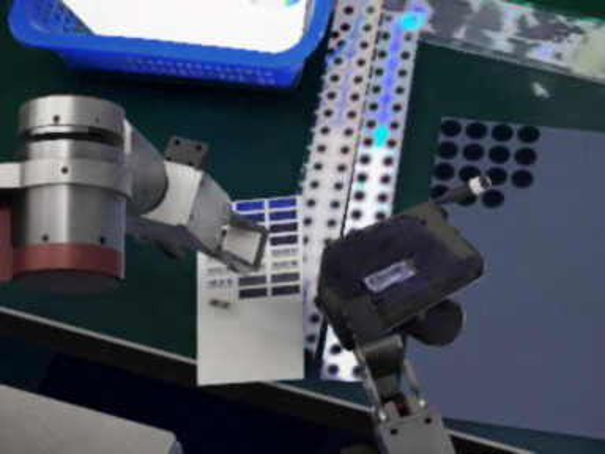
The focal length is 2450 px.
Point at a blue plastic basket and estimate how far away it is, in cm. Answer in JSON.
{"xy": [273, 70], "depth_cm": 186.1}
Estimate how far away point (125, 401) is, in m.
2.223
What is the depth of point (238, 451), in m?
2.187
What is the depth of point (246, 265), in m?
1.716
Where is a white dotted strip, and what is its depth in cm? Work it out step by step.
Position in the image: (367, 182)
Edge pixels: (362, 120), (408, 127)
Span in pixels = √((408 − 362)² + (127 − 120)²) = 47 px
True span ≈ 3.7 cm
Distance = focal length × true span / span in pixels = 2450 × 3.7 / 47 = 192.9 cm
